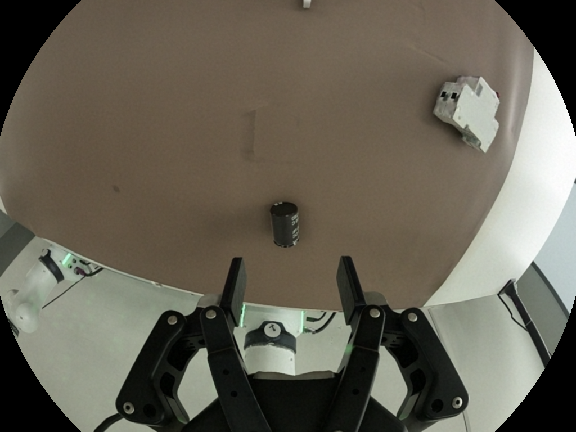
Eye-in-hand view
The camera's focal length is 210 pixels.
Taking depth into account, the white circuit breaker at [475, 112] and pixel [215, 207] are twelve inches apart.
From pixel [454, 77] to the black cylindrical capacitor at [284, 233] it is eleven inches.
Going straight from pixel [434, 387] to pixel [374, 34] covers ten inches.
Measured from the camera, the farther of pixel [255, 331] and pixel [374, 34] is pixel [255, 331].
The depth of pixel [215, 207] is nine inches.
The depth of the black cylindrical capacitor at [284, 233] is nine inches.
